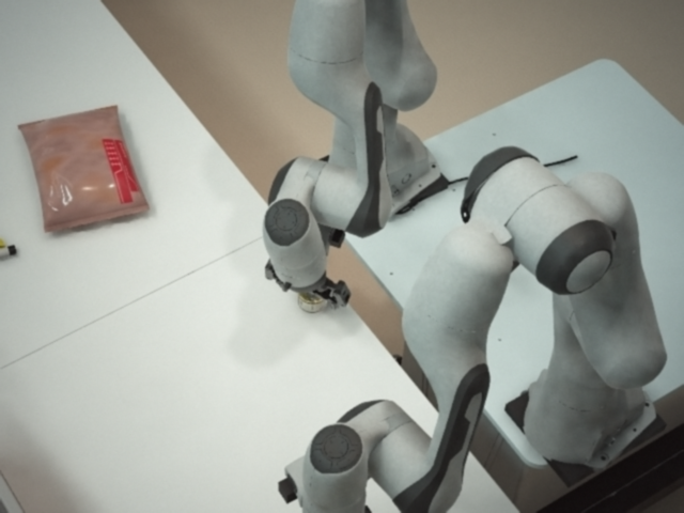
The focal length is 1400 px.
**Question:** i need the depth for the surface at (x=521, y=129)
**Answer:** 2.71 meters

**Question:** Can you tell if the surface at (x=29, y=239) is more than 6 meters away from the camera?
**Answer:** no

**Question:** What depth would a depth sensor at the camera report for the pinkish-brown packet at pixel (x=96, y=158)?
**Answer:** 2.52 meters

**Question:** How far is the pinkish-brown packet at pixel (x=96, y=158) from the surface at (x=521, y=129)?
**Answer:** 0.82 meters

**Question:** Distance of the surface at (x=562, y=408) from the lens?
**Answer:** 2.16 meters

